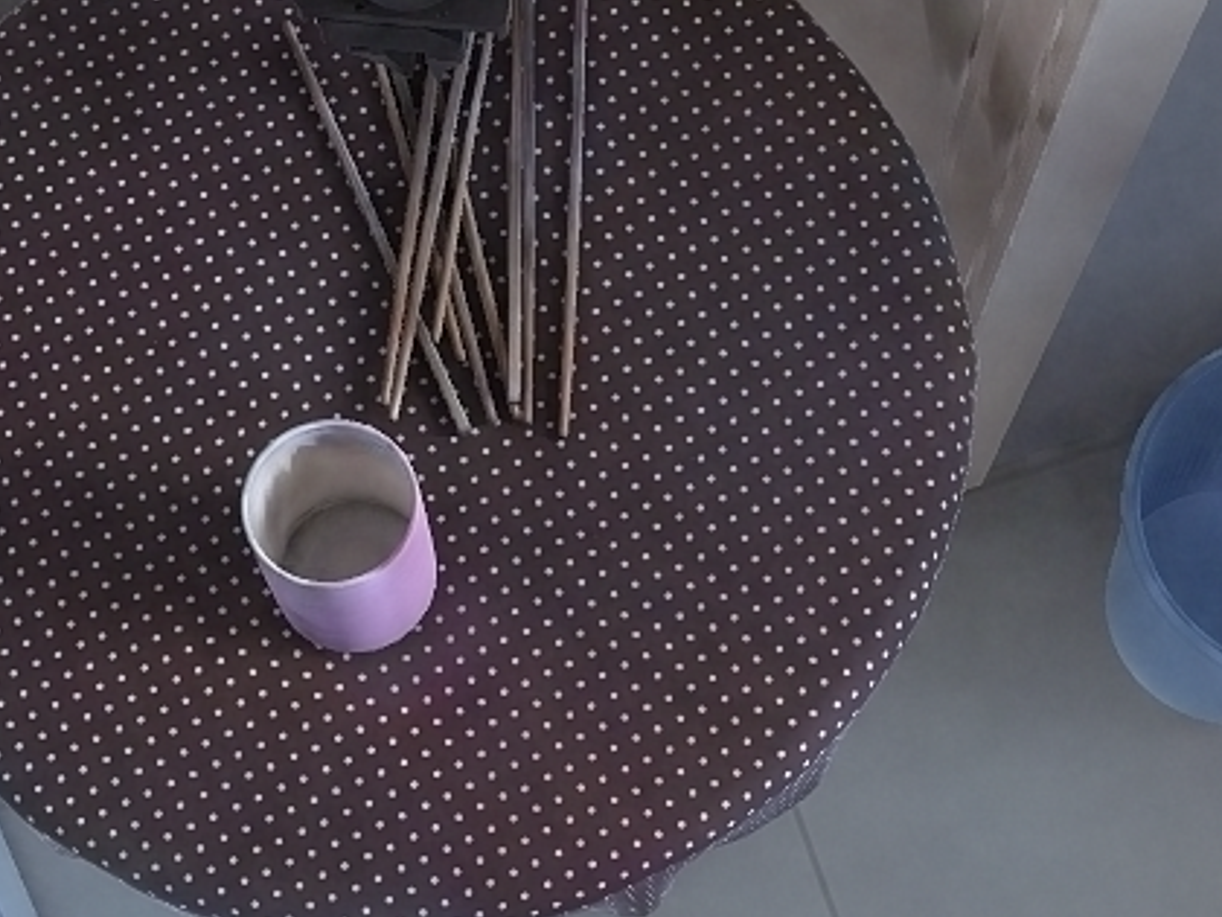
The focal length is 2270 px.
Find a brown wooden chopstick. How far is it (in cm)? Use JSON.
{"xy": [394, 330], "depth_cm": 116.5}
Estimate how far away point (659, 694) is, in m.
1.12
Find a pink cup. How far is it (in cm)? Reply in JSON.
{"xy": [347, 540], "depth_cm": 114.6}
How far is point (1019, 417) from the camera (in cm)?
179.4
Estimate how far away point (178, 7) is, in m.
1.24
